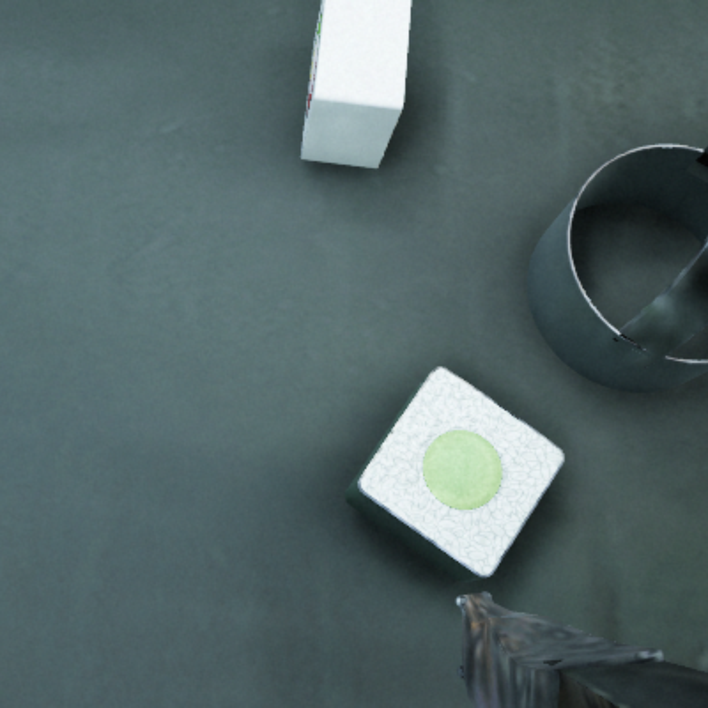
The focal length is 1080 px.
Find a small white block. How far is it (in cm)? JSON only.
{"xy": [361, 80], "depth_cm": 26.1}
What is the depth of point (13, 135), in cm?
29.5
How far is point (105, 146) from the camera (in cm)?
29.5
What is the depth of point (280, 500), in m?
0.272
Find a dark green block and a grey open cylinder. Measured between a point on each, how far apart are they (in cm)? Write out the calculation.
Dark green block: pixel (478, 461), depth ≈ 25.4 cm
Grey open cylinder: pixel (705, 199), depth ≈ 27.9 cm
Offset across the image ≈ 9.2 cm
Depth offset = 27.9 - 25.4 = 2.5 cm
Distance = √(offset across the image² + depth offset²) = √(9.2² + 2.5²) = 9.5 cm
